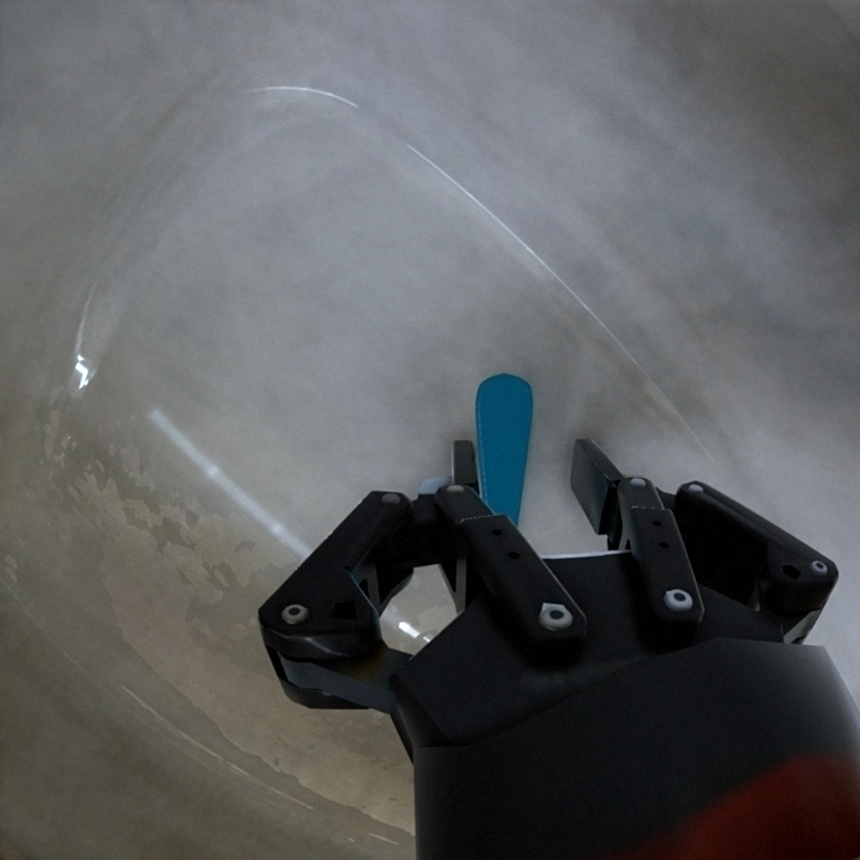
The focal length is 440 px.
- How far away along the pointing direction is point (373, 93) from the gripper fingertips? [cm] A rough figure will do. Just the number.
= 3
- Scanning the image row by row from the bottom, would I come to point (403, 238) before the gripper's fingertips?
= no
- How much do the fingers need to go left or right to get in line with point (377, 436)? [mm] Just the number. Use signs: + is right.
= -59
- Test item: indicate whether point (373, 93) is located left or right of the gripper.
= left
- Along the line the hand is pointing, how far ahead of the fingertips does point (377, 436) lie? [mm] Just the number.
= 14
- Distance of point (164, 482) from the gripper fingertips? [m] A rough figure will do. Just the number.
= 0.17
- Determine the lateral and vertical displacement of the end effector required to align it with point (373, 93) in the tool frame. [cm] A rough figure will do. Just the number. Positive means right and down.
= (-6, -15)
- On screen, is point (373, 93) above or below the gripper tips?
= above
